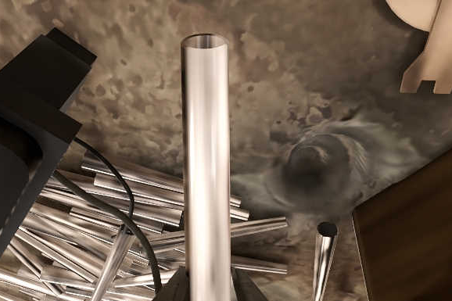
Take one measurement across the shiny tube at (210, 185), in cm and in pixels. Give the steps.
Physical span ≈ 1.2 cm
Opposite edges: (183, 185), (229, 185)
Apparent span = 229 - 183 = 46 px
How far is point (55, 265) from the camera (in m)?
0.501
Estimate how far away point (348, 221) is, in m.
0.380
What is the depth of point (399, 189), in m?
0.333
